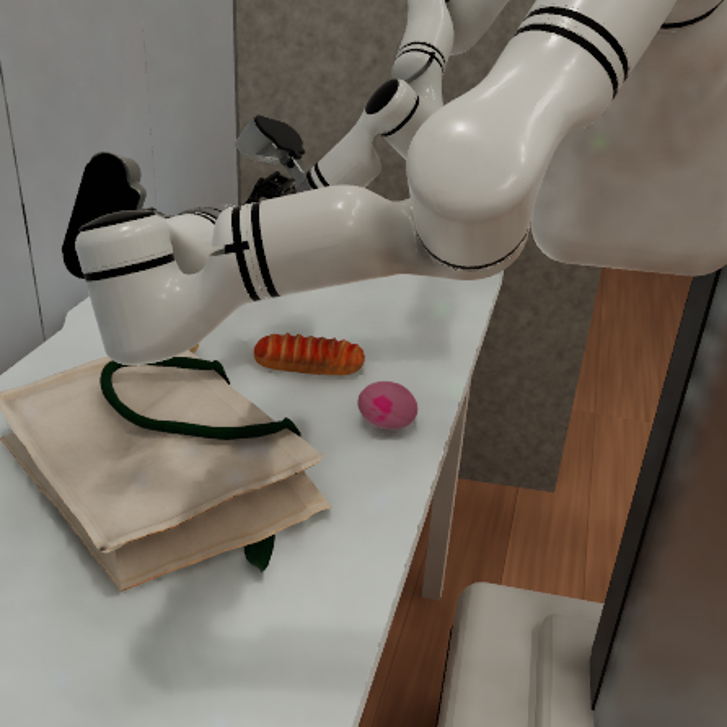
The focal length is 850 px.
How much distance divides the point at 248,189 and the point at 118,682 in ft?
4.318

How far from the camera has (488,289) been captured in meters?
1.394

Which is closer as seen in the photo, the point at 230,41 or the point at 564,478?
the point at 230,41

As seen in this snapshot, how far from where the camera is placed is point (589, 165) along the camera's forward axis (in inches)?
29.91

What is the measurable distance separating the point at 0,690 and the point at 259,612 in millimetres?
218

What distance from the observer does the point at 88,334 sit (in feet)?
3.881

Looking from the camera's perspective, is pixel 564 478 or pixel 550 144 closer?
pixel 550 144

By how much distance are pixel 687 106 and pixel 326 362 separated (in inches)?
21.26

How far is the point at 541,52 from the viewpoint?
48.6 centimetres

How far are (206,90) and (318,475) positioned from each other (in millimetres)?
967

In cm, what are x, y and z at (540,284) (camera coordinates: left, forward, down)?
(-39.0, 193.0, -17.3)

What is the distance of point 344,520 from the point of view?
0.843m

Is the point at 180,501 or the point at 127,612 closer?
the point at 127,612

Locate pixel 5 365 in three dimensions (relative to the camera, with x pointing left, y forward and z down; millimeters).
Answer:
(485, 1122, 3)

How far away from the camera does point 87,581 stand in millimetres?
743

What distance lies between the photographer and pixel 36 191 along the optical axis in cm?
114.0

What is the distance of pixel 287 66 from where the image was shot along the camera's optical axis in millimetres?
1709

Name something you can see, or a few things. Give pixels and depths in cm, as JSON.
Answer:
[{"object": "orange striped bread", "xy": [307, 351], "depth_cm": 110.2}, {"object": "beige handbag", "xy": [186, 445], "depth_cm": 84.9}]
